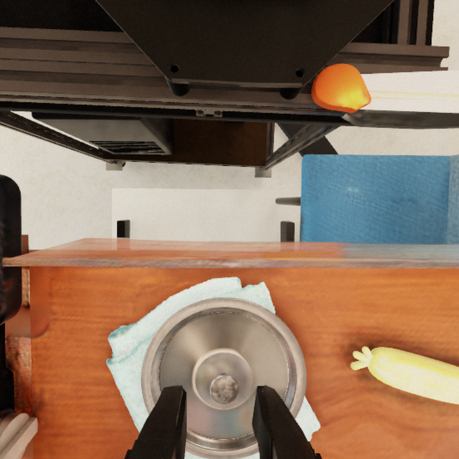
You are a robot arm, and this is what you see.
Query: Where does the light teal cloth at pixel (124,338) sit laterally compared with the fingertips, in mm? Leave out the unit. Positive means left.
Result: +60
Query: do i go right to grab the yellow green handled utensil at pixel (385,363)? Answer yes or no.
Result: Yes.
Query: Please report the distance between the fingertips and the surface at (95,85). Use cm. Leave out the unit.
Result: 20
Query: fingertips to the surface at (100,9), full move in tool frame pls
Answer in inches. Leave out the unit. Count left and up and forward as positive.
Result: +4, +10, +2
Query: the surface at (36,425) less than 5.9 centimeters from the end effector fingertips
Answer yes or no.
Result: No.
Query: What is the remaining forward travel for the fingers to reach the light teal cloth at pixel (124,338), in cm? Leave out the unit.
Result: 2
